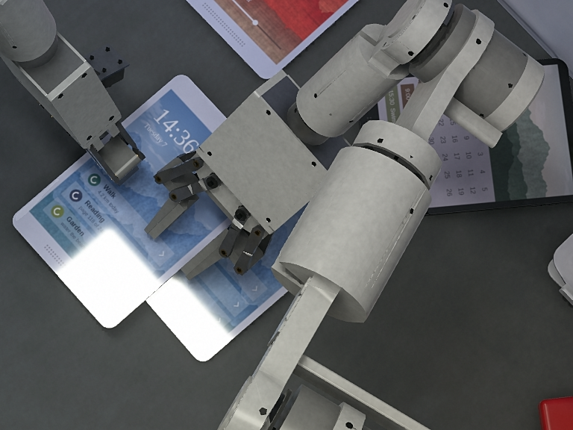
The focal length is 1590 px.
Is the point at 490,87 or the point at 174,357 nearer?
the point at 490,87

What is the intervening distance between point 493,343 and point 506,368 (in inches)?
0.96

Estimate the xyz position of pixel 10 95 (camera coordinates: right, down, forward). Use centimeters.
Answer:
(-24.7, -10.7, 142.1)

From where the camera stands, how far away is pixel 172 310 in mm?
1378

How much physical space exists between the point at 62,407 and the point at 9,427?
0.157 ft

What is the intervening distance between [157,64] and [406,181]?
0.451 m

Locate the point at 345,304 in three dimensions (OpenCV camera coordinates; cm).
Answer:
(3.9, 5.9, 103.4)

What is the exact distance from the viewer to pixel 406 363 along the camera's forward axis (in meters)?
1.379

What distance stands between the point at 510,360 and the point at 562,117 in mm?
223

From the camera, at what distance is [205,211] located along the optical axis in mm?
1373

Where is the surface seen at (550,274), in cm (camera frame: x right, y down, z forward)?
(23.2, 5.2, 139.2)

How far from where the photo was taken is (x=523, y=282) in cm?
139.5

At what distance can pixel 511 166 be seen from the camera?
1408 mm

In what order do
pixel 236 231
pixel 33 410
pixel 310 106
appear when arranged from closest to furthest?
pixel 310 106 → pixel 236 231 → pixel 33 410

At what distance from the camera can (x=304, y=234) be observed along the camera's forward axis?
1028 millimetres

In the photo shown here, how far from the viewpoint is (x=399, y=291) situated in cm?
139.2

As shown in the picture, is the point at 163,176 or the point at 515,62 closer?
the point at 515,62

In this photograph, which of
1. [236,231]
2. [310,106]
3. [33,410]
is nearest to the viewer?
[310,106]

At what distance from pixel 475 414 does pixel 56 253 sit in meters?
0.388

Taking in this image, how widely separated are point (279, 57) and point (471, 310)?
284 mm

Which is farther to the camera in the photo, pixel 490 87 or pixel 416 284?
pixel 416 284

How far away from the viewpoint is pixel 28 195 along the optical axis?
1404mm

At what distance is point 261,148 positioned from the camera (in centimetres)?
121.4
